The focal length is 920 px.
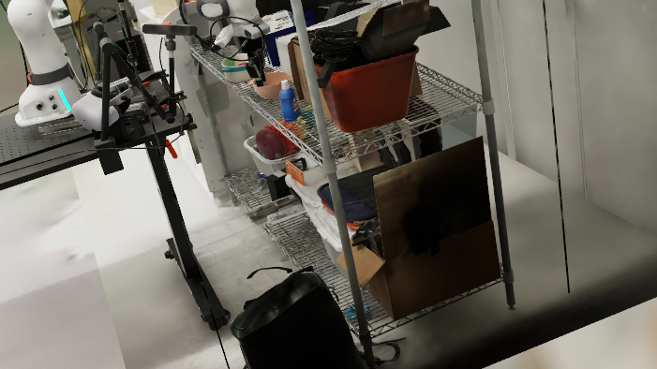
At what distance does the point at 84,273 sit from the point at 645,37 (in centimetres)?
228.9

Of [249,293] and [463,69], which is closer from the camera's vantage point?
[249,293]

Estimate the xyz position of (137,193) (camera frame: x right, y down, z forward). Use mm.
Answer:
(-883, 41, 4281)

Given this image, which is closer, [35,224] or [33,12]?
[33,12]

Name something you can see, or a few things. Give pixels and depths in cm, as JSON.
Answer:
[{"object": "red-orange basket", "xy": [380, 88], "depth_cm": 255.5}]

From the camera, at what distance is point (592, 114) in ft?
10.693

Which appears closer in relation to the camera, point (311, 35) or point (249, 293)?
point (311, 35)

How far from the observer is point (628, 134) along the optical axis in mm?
3117

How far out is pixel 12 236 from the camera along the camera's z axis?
4.134m

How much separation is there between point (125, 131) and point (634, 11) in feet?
5.304

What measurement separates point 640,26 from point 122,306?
2.062m

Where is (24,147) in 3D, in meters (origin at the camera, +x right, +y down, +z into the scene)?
(-0.948, -0.116, 2.898)

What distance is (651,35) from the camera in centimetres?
283.4

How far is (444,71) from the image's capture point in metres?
4.152

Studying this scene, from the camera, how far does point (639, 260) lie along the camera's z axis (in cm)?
308.1

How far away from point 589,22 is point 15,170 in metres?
1.905

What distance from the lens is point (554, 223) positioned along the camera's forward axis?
3.384m

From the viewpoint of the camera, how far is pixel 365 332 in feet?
9.085
